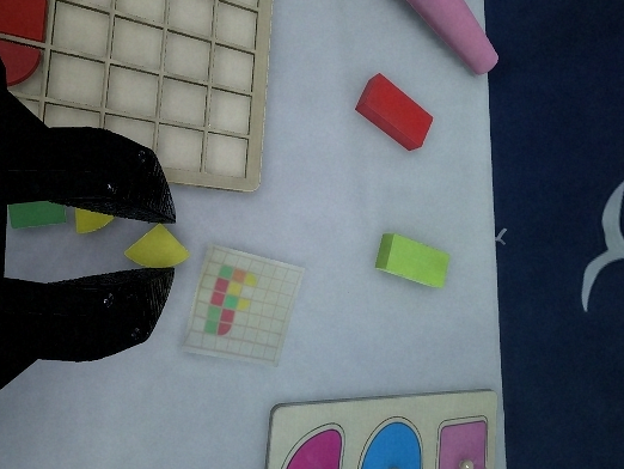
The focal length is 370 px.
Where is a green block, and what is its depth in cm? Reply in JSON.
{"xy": [421, 263], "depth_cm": 28.4}
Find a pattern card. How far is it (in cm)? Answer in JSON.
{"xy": [239, 309], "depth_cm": 24.1}
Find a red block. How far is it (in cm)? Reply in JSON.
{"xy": [398, 113], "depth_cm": 28.0}
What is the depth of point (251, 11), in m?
0.245
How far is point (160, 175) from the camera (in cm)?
16.7
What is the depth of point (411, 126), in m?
0.285
